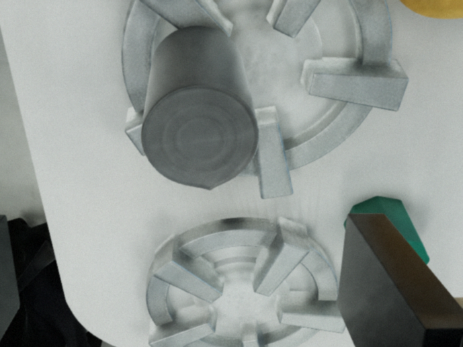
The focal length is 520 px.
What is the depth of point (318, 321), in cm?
34.9
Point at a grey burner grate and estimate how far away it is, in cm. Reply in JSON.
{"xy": [211, 304], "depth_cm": 36.5}
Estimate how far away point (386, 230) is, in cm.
9.2
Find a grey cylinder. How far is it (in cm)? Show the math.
Pixel: (213, 132)
Opposite edges: (145, 98), (256, 115)
Size in pixels = √((256 − 145)² + (115 − 98)²) = 112 px
Real size ≈ 4.1 cm
Depth = focal length × real size ÷ size in pixels = 520 × 4.1 ÷ 112 = 19.0 cm
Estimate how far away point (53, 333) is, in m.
0.802
